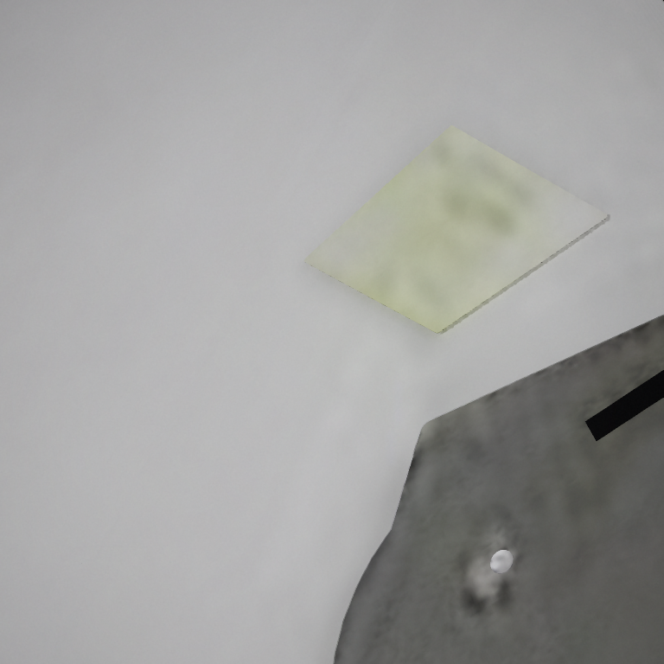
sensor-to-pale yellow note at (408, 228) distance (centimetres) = 60.9
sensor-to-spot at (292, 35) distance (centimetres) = 71.1
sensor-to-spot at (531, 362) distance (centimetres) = 54.9
